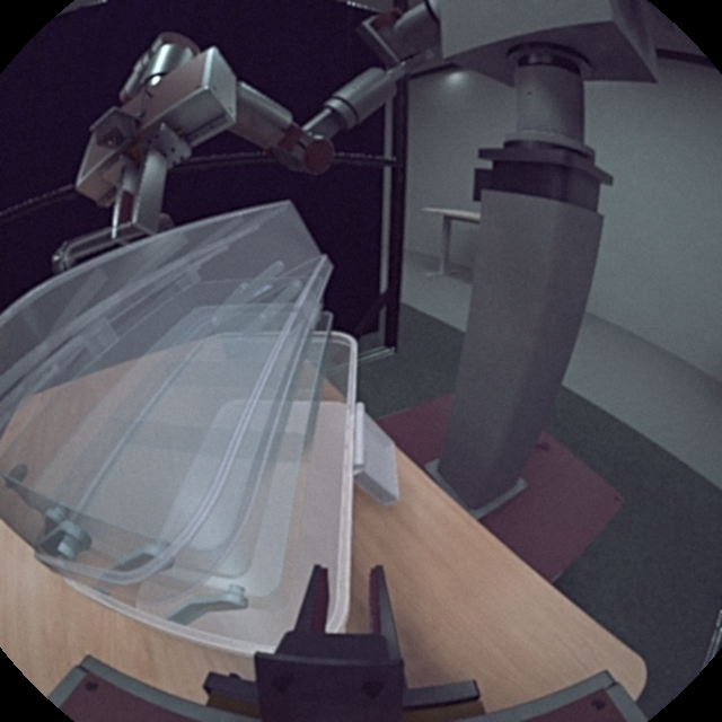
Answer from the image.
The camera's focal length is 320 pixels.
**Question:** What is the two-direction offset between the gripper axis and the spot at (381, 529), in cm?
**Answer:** 2.4 cm to the right / 4.9 cm down.

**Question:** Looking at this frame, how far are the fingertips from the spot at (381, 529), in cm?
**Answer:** 14.0 cm.

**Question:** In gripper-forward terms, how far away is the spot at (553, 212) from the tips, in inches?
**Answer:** 6.8 in.

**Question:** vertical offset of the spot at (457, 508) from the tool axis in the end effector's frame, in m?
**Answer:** 0.040 m down.

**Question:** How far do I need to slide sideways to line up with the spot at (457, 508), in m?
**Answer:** 0.098 m to the right.

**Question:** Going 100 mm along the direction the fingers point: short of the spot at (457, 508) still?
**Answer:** Yes.

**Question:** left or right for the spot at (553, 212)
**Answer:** Right.

